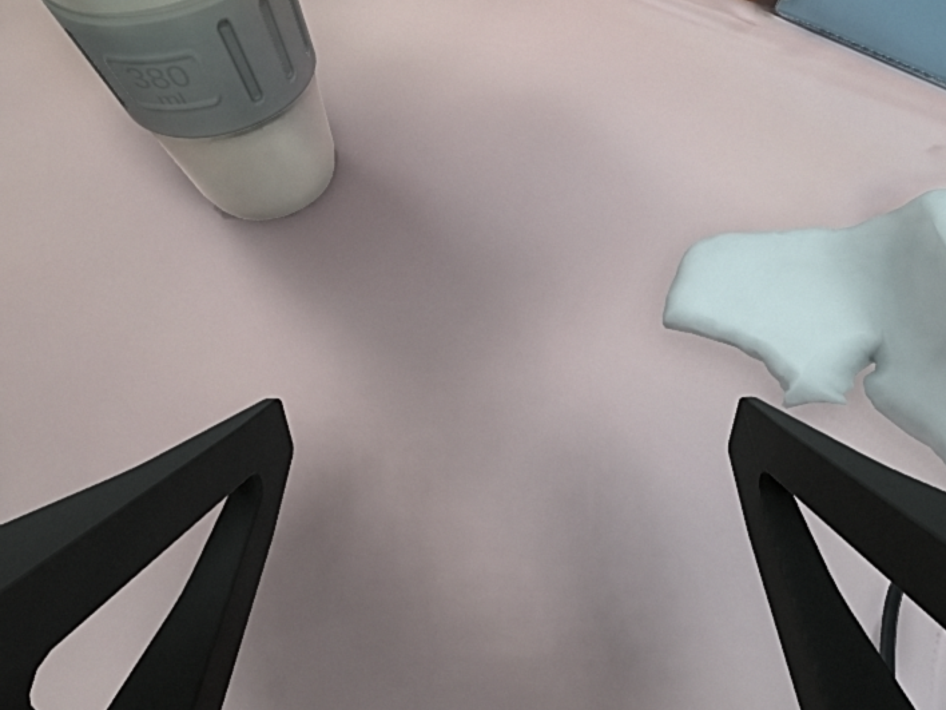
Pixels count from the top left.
Along the gripper's own up/down axis, how far is point (251, 114) from the gripper's pointing line? I need it in centimetres.
up: 3.0
Quick sanity check: is the pale grey cloth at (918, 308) closer than 10 cm to the end effector tips?
No.
Approach-axis distance from fingertips to point (251, 114), please. I need it in centimetres.
14.2
Which way is point (251, 114) from the fingertips, left or right, and how far? I need it in centimetres.
left: 9.9
